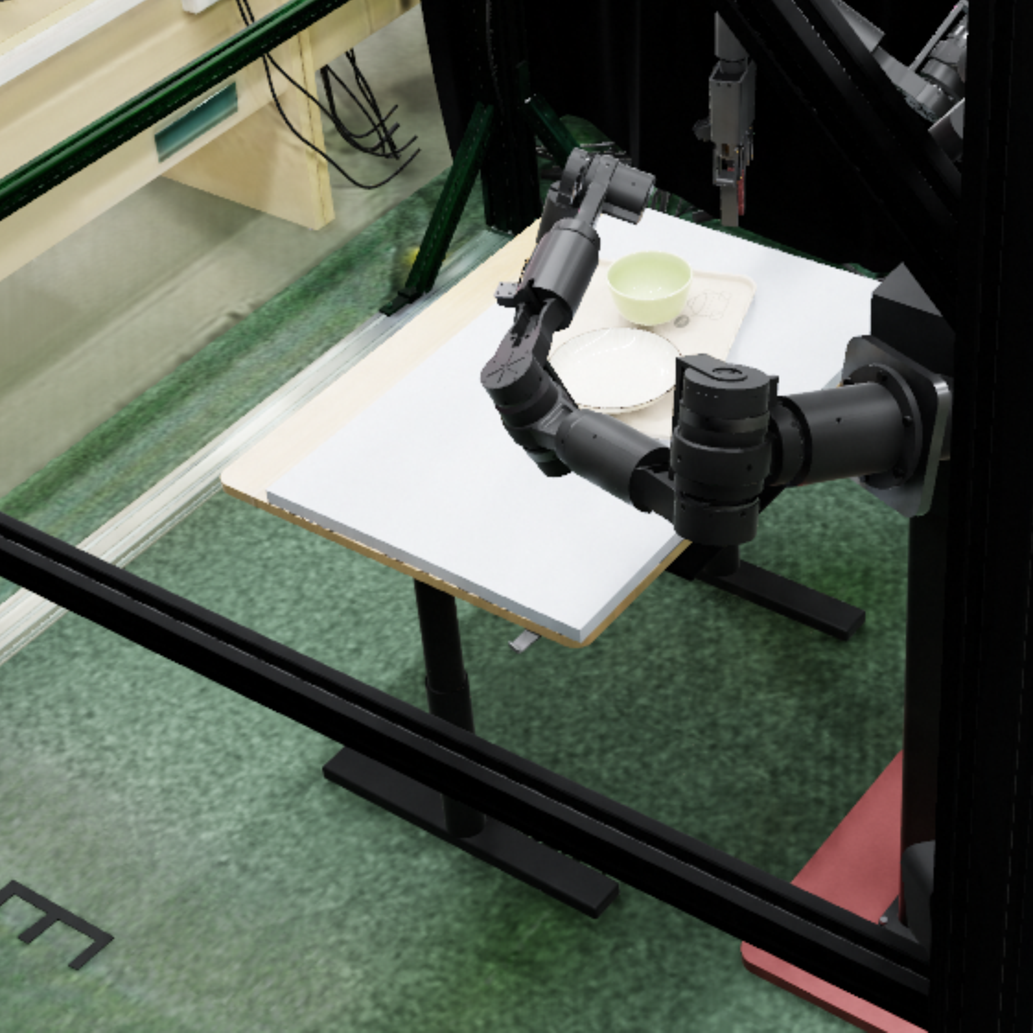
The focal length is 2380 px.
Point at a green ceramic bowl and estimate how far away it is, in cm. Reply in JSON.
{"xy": [658, 284], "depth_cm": 336.8}
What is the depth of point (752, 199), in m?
4.532
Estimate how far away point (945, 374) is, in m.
2.487
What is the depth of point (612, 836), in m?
1.832
